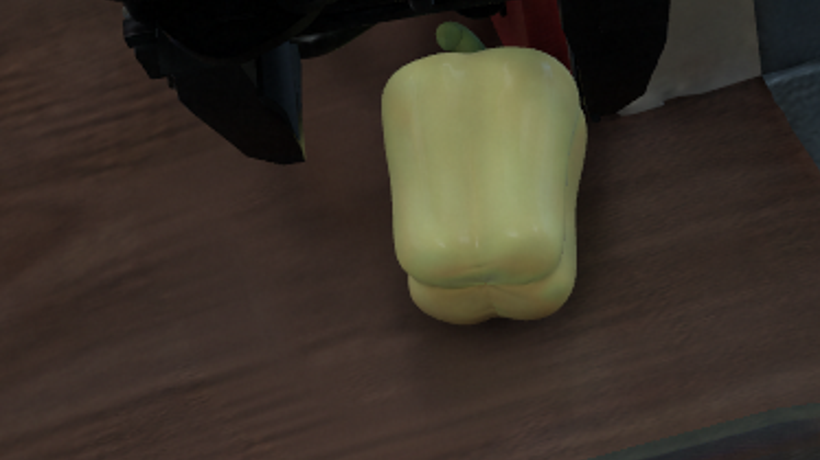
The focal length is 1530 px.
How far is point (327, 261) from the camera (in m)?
0.374
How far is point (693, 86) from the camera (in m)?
0.374
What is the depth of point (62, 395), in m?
0.368
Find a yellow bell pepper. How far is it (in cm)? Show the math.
Location: (481, 130)
Edge pixels: (484, 44), (484, 321)
Apparent span = 321 − 44 = 277 px
True span ≈ 6.3 cm
Distance from the camera = focal length × true span / apparent span = 1530 × 6.3 / 277 = 34.8 cm
